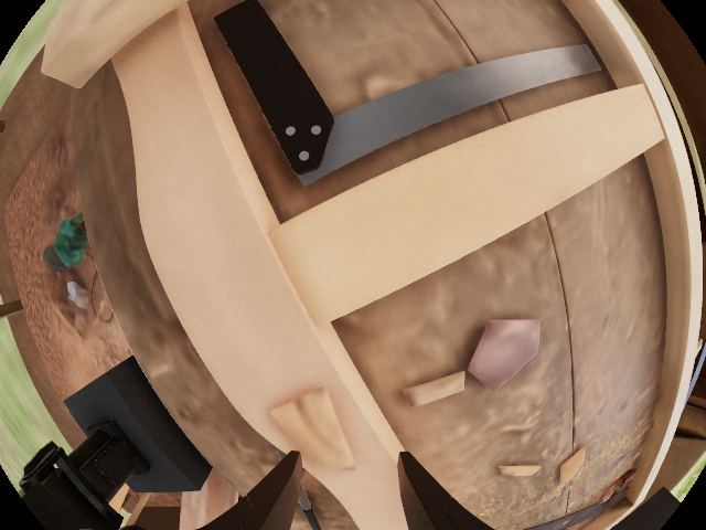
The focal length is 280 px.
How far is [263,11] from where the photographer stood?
112mm

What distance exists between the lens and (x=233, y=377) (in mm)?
117

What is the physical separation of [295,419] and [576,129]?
204 mm

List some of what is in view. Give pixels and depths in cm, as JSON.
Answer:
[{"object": "try square", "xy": [413, 105], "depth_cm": 12.8}, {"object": "tan chip", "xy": [323, 435], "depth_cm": 11.4}, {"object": "splinter", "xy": [449, 387], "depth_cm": 14.8}, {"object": "flat purple scrap", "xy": [499, 342], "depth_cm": 14.2}]

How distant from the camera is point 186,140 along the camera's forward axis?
10.2cm

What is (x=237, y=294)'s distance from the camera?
4.39 inches

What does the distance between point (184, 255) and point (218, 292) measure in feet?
0.077

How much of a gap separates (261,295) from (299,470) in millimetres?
76

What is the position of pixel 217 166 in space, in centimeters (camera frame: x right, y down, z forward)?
(-5.7, -4.2, 10.4)

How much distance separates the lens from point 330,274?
0.372ft

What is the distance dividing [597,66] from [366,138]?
0.713 ft

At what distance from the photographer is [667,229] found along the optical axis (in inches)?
5.08

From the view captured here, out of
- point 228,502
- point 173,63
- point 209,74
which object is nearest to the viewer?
point 173,63

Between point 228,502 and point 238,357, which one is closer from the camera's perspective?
point 238,357

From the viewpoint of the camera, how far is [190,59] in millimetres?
96

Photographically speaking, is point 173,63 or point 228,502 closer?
point 173,63

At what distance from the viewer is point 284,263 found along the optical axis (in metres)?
0.113

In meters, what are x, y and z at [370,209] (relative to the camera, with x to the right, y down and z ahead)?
(0.007, -0.022, 0.110)
